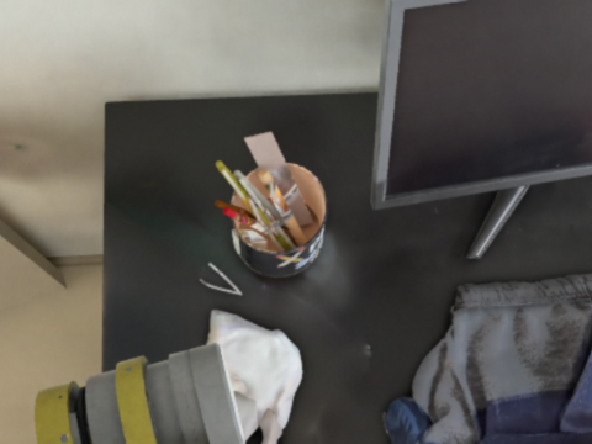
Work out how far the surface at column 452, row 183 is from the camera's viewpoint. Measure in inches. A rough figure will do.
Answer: 32 in
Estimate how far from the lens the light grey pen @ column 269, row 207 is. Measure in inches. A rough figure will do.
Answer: 33 in
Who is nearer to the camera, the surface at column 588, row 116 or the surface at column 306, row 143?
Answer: the surface at column 588, row 116
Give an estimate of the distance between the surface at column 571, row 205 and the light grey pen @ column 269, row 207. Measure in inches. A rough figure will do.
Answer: 14 in
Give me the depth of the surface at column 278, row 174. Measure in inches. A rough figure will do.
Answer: 33 in
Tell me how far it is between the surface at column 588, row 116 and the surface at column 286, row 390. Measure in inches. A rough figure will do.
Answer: 16 in
